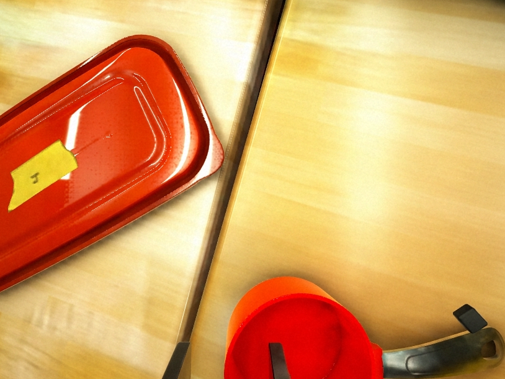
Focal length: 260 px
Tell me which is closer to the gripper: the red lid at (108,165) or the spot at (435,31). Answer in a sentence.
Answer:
The red lid is the closer one.
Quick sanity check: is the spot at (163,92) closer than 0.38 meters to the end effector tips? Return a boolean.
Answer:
True
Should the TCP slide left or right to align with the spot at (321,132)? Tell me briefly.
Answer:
Right, that's it.
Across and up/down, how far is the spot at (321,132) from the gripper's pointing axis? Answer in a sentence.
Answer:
The sideways and vertical offset from the gripper's axis to the spot at (321,132) is 0.056 meters to the right and 0.123 meters up.
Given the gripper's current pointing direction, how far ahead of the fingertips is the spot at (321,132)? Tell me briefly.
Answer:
Close to 0.031 meters.
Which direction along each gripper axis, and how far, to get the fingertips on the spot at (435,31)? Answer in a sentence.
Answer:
Move the gripper 0.122 meters to the right, 0.181 meters up and 0.019 meters forward.
